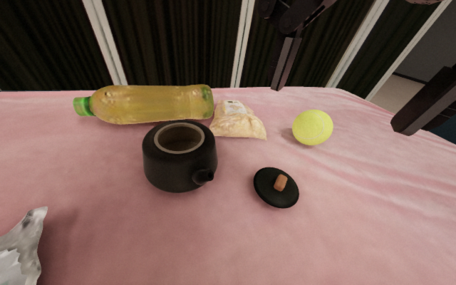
- farther from camera (the yellow green drink bottle located at (167, 101) vs the small disk): the yellow green drink bottle
- the black container width (real): 83 millimeters
- the yellow green drink bottle located at (167, 101)_width: 60 millimeters
- the small disk located at (273, 184) / the yellow green drink bottle located at (167, 101) distance: 209 millimeters
- the black container-the beige snack bag located at (233, 124) closer to camera: the black container
- the yellow green tennis ball range from camera: 243 millimeters
